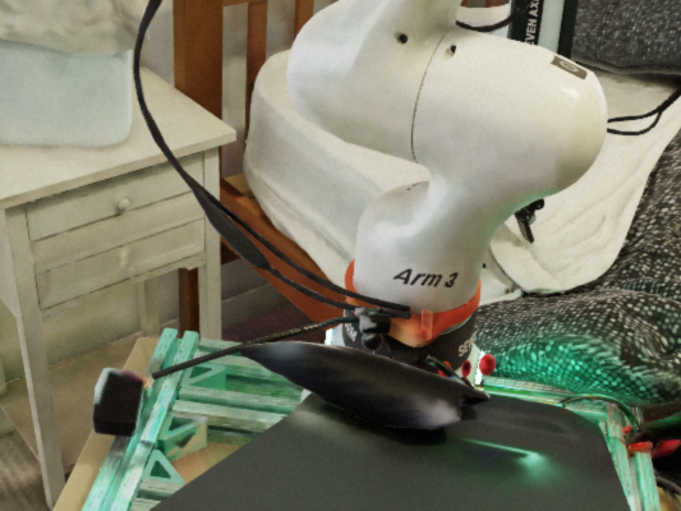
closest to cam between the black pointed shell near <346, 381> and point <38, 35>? The nearer one is the black pointed shell near <346, 381>.
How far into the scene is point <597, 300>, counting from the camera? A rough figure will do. It's about 3 ft away.
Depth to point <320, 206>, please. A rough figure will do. Its depth is about 5 ft.
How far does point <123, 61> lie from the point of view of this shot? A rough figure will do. I'd estimate 5 ft.
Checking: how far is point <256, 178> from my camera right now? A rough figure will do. The depth is 6 ft.
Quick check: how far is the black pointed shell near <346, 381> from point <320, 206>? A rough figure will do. Looks like 3 ft.
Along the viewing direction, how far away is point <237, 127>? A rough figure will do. About 6 ft.
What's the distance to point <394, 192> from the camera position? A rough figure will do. It's roughly 3 ft from the lens.
